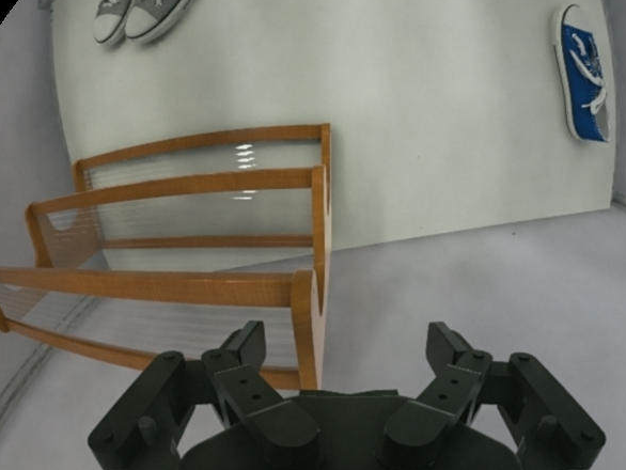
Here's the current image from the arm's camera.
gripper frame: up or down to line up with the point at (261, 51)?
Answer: up
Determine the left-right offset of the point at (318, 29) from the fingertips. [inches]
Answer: left 1.4in
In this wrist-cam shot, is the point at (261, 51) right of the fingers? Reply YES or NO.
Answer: NO
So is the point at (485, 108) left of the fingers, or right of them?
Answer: right
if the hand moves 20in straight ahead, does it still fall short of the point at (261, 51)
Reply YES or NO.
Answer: NO
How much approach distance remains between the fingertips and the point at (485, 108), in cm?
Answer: 25.8cm
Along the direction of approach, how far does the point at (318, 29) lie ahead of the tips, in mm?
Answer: 225mm
